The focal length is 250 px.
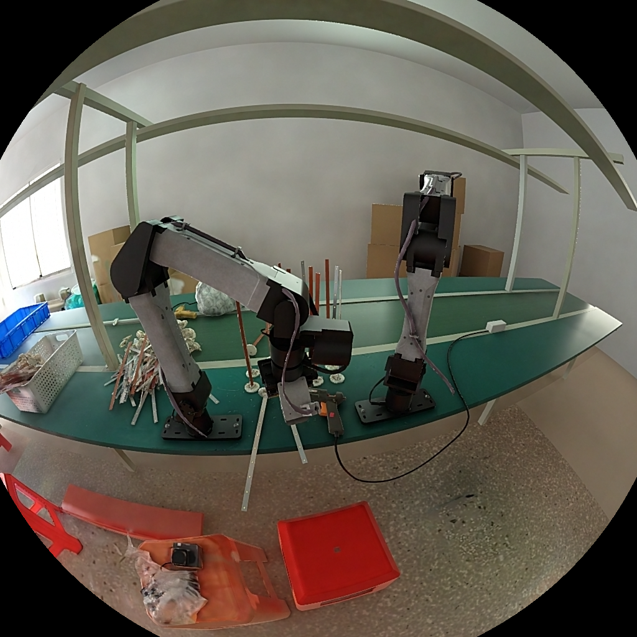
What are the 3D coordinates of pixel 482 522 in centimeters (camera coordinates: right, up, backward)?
(77.3, -96.1, -68.1)

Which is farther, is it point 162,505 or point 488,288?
point 488,288

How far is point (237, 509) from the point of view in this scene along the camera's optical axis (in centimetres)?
85.3

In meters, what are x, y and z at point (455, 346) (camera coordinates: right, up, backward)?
(0.492, -0.100, -0.786)

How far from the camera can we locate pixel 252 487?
0.974 meters

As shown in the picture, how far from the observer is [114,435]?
41.7cm

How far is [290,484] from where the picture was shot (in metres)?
1.004

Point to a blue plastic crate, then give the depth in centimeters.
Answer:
[43, 314], 96.5 centimeters

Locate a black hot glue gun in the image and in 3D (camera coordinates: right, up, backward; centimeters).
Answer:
[333, 418], at (3.3, -21.9, -50.3)

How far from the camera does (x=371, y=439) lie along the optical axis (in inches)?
49.15

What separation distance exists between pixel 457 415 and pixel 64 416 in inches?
76.67

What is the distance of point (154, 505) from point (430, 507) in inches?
53.01

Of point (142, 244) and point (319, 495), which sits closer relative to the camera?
point (142, 244)

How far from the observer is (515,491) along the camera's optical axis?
29.97 inches

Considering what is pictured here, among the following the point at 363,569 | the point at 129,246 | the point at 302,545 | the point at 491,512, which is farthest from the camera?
the point at 491,512

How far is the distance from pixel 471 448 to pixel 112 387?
172.2cm

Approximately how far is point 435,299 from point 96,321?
148.9 cm

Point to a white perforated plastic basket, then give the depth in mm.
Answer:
(72,364), 587 mm

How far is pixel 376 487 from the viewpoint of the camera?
0.973 m

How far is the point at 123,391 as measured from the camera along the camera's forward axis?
524 millimetres
